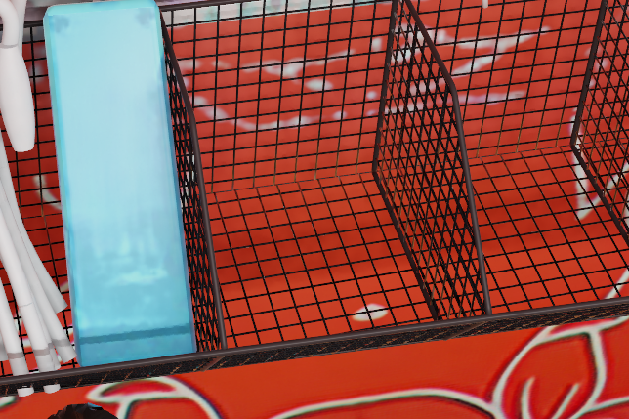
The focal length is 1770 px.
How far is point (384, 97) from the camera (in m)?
0.841
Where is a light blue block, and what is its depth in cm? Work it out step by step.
Position in the image: (110, 161)
Edge pixels: (56, 164), (173, 142)
Size in the image = √((173 − 56)² + (164 − 142)²) = 119 px
Physical size ≈ 5.1 cm
Depth = focal length × physical size ÷ size in the image = 1770 × 5.1 ÷ 119 = 75.9 cm
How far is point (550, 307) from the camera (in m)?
0.727
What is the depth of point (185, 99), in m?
0.727
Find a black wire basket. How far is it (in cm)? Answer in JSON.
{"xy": [500, 320], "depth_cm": 74.1}
